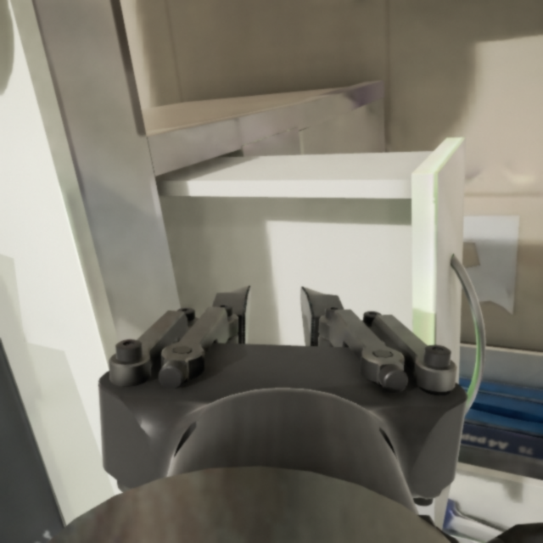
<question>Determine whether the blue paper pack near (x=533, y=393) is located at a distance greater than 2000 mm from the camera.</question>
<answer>no</answer>
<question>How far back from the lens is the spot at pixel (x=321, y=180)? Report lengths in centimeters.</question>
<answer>roughly 33.7 cm</answer>
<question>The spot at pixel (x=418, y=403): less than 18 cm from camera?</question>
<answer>yes</answer>
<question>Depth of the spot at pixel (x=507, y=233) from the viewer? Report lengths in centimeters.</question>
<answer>roughly 93.0 cm</answer>
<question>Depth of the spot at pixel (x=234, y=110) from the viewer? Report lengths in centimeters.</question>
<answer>roughly 70.8 cm</answer>
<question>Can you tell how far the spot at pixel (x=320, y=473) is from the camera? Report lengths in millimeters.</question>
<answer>roughly 74 mm</answer>
